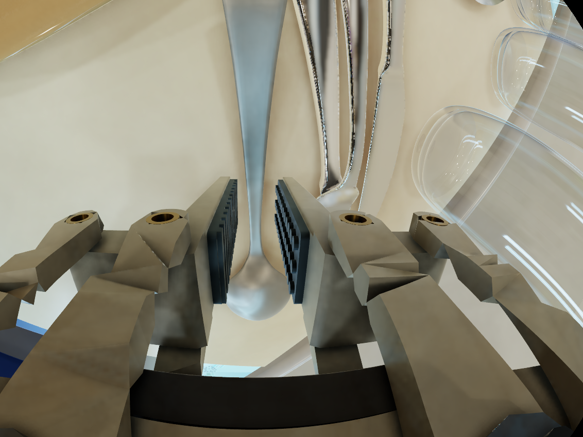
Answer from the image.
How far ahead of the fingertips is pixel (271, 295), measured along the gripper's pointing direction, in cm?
2.3
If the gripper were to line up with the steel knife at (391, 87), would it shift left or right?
right
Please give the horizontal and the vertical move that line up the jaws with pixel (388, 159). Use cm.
right 7.1; up 1.7
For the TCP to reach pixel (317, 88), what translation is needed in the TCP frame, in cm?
right 2.6; up 4.7; forward 0.9
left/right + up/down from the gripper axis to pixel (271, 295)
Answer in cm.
right 0.8; down 6.4
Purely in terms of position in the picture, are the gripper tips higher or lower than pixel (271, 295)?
higher
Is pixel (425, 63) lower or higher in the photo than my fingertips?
higher
